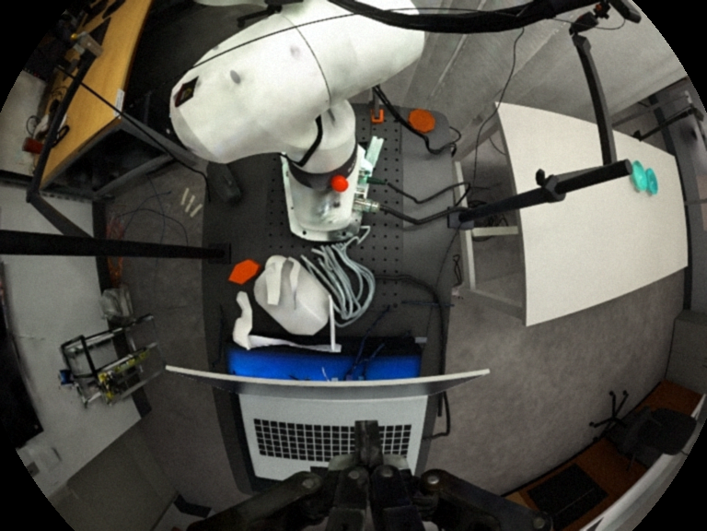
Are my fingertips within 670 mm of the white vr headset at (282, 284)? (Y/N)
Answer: Y
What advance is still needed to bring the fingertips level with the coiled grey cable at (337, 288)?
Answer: 439 mm
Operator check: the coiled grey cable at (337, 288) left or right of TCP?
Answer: left
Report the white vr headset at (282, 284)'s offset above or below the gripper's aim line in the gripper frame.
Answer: up: 37 mm
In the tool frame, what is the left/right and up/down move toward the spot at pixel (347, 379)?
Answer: left: 19 mm / down: 155 mm
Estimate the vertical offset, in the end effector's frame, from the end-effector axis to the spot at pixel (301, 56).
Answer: up: 245 mm
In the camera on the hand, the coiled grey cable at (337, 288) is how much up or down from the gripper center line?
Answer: up: 17 mm
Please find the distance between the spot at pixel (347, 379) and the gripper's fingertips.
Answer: 388 mm
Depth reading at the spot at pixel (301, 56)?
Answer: 149 mm
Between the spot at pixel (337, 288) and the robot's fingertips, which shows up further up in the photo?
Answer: the spot at pixel (337, 288)
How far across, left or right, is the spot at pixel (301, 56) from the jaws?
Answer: left: 44 mm
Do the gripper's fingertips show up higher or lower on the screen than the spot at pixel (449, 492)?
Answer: higher
